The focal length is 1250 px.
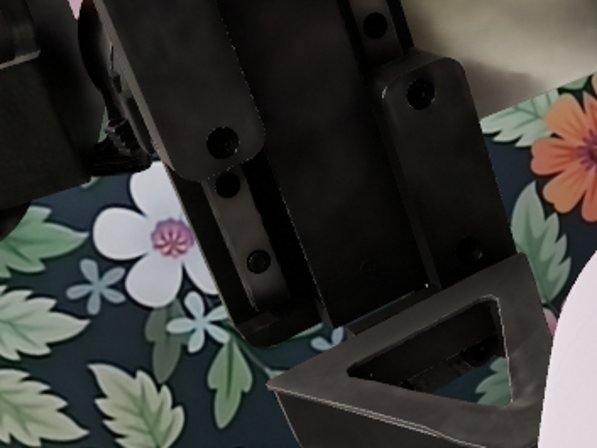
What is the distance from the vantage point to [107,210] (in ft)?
2.441

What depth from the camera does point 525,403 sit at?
0.234 metres

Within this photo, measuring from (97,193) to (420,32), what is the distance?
1.513 feet

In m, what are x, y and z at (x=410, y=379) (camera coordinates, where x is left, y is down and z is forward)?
(-0.026, 0.036, 0.289)

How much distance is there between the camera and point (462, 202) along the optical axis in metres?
0.290

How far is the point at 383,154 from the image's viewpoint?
288 millimetres

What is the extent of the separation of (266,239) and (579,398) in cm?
16.9

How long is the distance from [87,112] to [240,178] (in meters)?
0.100

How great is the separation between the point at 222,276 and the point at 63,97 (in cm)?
7.9

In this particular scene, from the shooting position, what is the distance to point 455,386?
804mm

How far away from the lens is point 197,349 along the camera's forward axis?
2.543 ft

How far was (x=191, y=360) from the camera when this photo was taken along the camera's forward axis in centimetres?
77.7

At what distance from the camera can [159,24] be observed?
0.843ft

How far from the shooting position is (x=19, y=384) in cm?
76.4

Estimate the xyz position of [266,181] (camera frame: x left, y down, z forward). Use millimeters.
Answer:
(7, -10, 296)

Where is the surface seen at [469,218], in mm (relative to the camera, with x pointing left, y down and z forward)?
(-40, -1, 292)
